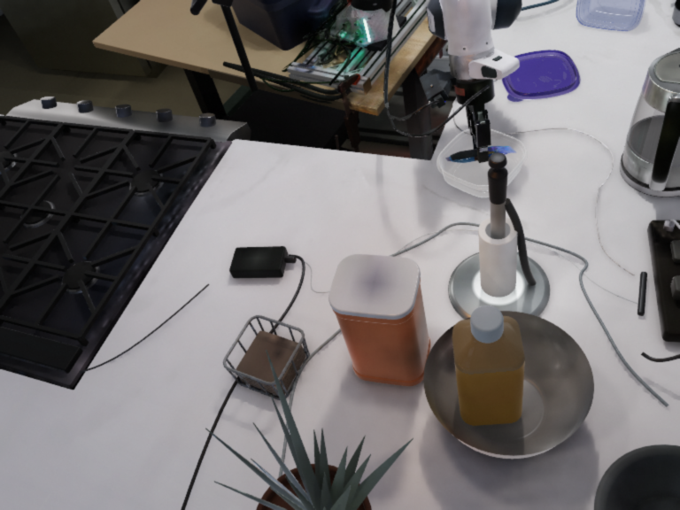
distance between the paper towel holder near (510,274) and the bottle near (476,353) (cm):
27.2
depth of the potted plant near (331,495) (cm):
77.6
the orange canister near (380,340) camera depth (cm):
101.8
the bottle near (476,353) camera range (cm):
89.9
the wire basket near (230,372) depth (from camera) (cm):
114.8
the paper towel holder near (510,274) vs the point at (349,44) closest:
paper towel holder near (510,274)
